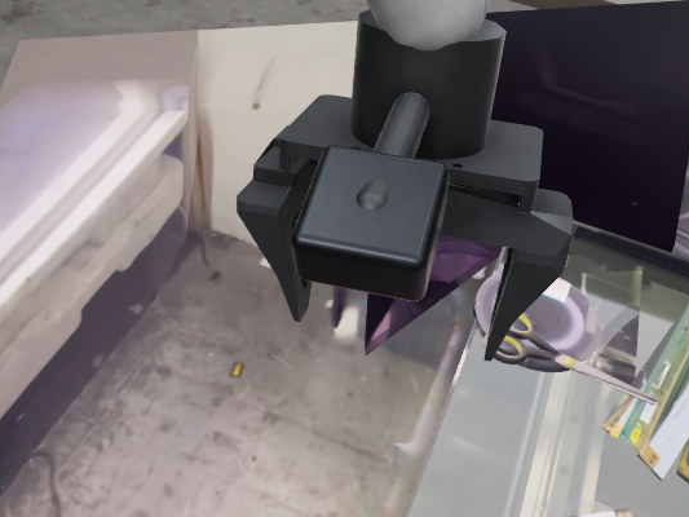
What depth would a depth sensor at the camera report for point (278, 212)? (Unit: inches)
12.2 inches
What depth would a depth sensor at the camera report for the scissors at (572, 362)? (Unit: inches)
28.1 inches
What depth would a depth sensor at the camera report for point (463, 166)? (Unit: inches)
11.3 inches
What depth would a depth sensor at the camera report for point (538, 265)? (Unit: inches)
11.5 inches
What depth would a depth sensor at the camera report for point (414, 241)? (Unit: inches)
8.8 inches
What depth would a depth sensor at the camera report for point (475, 51)? (Unit: inches)
10.8 inches
Need depth of point (491, 332) from the camera. (Unit: inches)
13.1 inches
Give the depth of point (407, 18) relative to the camera. (Unit: inches)
10.4 inches
